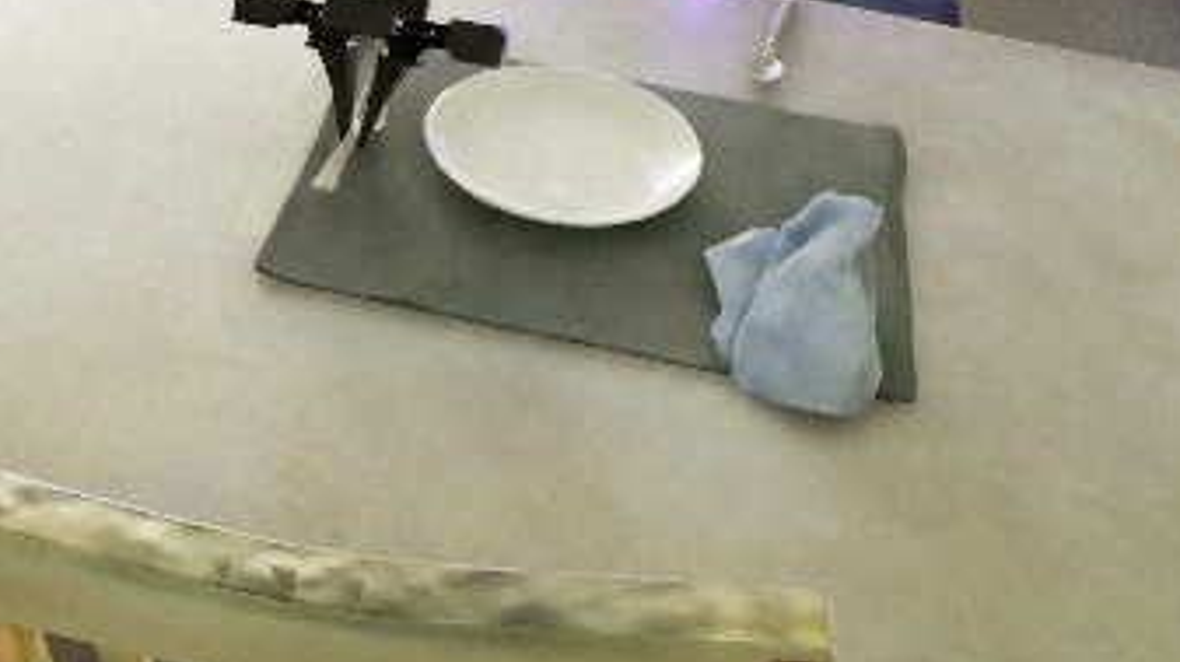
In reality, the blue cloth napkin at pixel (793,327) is 9.6 cm wide.
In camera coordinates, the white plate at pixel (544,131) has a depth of 123.8 cm.
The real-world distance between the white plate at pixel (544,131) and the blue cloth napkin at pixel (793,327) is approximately 27.7 cm.
